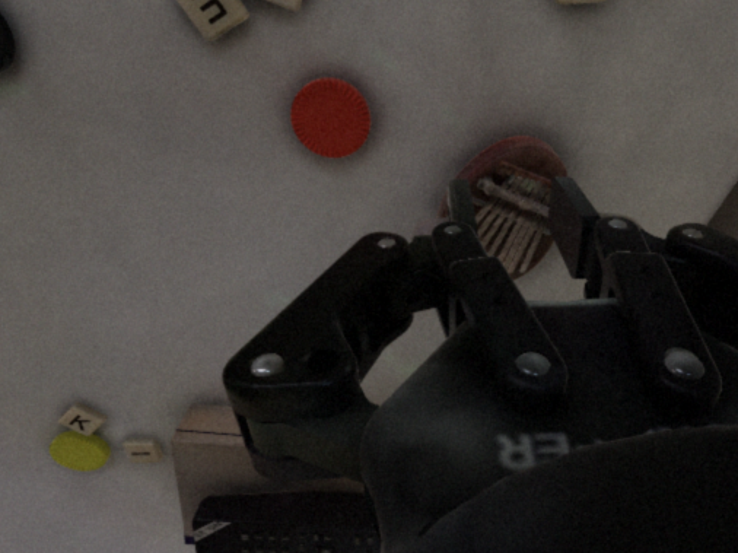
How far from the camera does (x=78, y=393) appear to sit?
1.010 ft

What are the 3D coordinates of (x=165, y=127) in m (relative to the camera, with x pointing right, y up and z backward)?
(-0.083, 0.064, -0.209)

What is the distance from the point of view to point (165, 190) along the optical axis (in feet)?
0.74

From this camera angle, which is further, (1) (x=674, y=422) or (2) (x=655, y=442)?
(1) (x=674, y=422)

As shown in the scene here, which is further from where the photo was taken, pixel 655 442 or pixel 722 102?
pixel 722 102

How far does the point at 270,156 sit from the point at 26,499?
1.046 ft

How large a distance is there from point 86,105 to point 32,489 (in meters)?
0.28

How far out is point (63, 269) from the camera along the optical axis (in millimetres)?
256

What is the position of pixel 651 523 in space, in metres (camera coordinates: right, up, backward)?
(0.023, -0.020, -0.036)

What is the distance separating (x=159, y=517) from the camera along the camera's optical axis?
0.38 m

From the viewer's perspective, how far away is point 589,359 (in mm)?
83

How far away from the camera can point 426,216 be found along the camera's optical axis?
8.71 inches

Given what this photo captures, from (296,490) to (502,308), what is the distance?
9.85 inches

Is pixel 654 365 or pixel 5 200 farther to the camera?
pixel 5 200

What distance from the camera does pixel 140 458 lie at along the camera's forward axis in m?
0.33

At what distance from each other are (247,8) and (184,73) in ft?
0.12

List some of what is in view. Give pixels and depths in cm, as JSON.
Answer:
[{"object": "black remote control", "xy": [264, 536], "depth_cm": 28.5}, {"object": "red disc", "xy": [340, 113], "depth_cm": 19.1}]

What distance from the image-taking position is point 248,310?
263 mm
